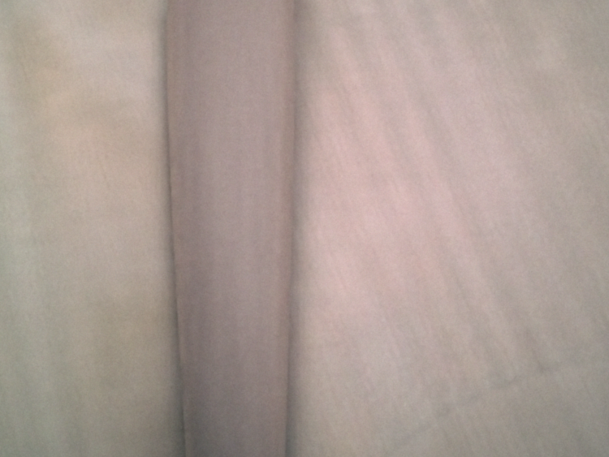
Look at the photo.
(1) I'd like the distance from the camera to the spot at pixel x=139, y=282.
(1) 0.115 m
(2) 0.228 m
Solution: (1)
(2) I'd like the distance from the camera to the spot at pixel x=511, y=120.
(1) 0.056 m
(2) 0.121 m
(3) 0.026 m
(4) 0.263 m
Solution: (2)
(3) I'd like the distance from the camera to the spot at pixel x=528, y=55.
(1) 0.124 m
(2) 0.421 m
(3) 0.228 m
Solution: (1)
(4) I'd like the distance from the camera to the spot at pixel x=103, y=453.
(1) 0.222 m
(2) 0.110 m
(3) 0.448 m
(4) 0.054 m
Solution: (2)
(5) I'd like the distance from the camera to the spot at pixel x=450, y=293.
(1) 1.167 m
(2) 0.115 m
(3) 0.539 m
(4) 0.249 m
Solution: (2)
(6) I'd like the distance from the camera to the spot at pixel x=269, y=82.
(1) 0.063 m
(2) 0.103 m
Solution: (2)
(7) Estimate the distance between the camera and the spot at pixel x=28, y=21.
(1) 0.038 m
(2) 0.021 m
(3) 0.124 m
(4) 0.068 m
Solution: (3)
